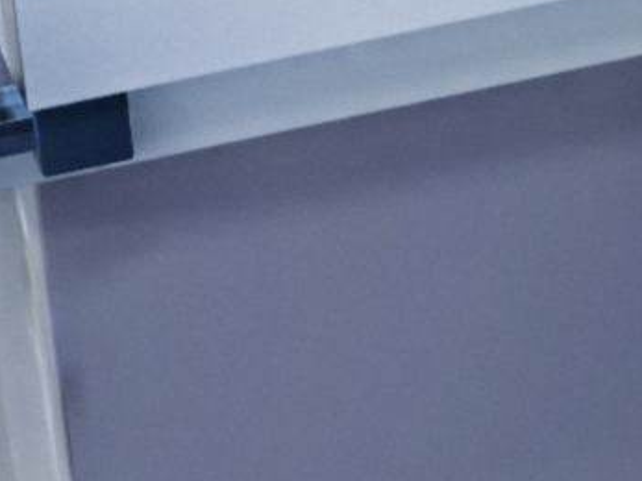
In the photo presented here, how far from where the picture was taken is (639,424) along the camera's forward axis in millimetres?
1271

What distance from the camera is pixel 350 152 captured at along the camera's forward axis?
122.1 cm

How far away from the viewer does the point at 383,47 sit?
1.143m

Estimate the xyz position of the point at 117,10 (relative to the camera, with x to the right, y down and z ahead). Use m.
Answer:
(-0.033, -0.037, 1.085)

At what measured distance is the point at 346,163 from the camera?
122.2 cm

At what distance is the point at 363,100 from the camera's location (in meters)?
1.148

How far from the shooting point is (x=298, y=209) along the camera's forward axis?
1.225 m

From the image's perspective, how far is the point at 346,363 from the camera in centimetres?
124.6

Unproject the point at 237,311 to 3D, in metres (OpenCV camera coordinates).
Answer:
(-0.015, 0.013, 1.234)

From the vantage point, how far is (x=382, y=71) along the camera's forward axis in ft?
3.758

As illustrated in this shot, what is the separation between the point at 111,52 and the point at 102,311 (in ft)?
0.472

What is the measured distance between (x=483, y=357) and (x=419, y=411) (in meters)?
0.016

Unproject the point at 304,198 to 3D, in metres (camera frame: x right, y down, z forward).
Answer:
(-0.003, -0.008, 1.224)

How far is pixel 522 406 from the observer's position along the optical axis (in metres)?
1.262
